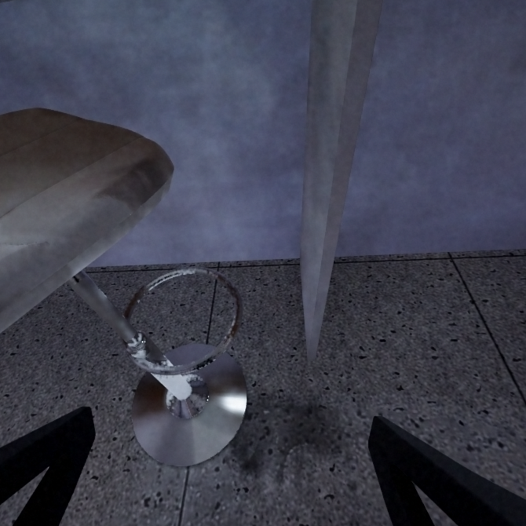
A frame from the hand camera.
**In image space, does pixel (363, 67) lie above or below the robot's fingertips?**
Pixel (363, 67) appears above the robot's fingertips in the image.

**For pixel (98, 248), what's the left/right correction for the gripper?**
Maybe 132 mm to the left.

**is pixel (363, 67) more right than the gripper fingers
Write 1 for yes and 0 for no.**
1

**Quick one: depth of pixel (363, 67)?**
I'd estimate 311 mm.

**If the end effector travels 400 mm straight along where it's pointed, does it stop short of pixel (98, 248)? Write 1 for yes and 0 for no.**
0

